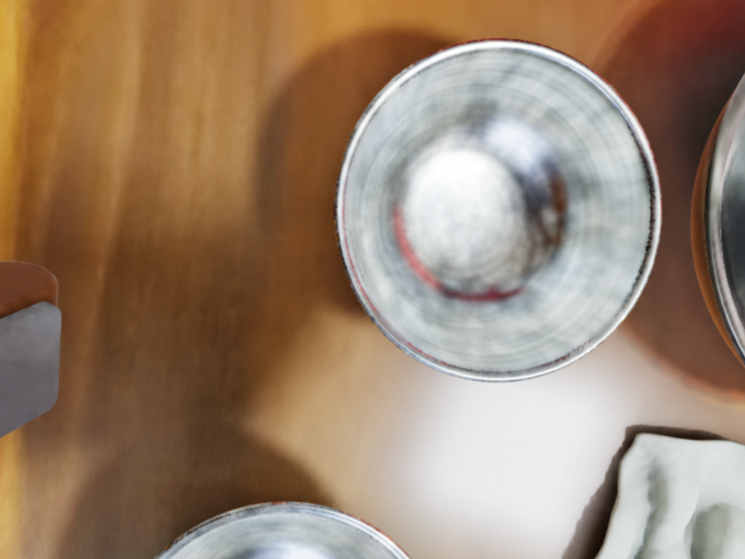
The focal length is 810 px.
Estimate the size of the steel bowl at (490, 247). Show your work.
Real size ≈ 11.9 cm
Opposite edges: (498, 38), (498, 382)
Size in pixels = 382 − 38 = 344 px
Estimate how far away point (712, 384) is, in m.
0.35
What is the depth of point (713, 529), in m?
0.34
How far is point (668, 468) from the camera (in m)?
0.34
